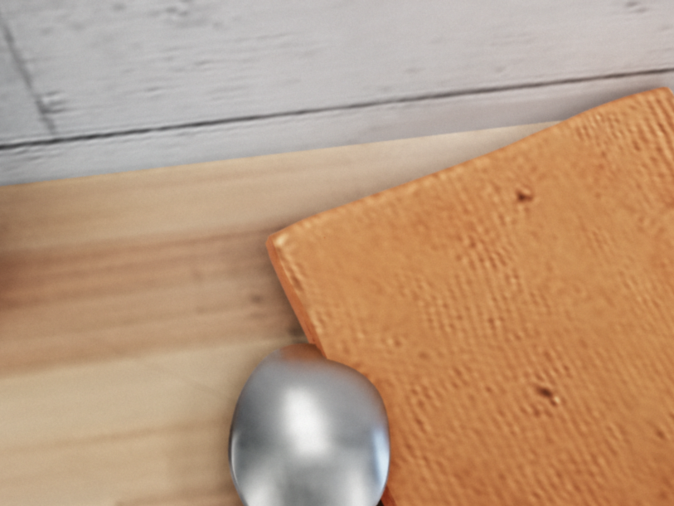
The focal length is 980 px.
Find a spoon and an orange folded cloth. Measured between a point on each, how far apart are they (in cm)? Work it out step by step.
Spoon: pixel (283, 425), depth: about 18.2 cm
Orange folded cloth: pixel (531, 407), depth: about 19.4 cm
Difference in the image plane: about 4.8 cm
Depth difference = 19.4 - 18.2 = 1.2 cm
Straight-line distance = sqrt(difference in the image plane^2 + depth difference^2) = sqrt(4.8^2 + 1.2^2) = 4.9 cm
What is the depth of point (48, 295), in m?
0.214
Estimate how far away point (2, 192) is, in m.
0.226
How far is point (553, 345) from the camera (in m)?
0.200
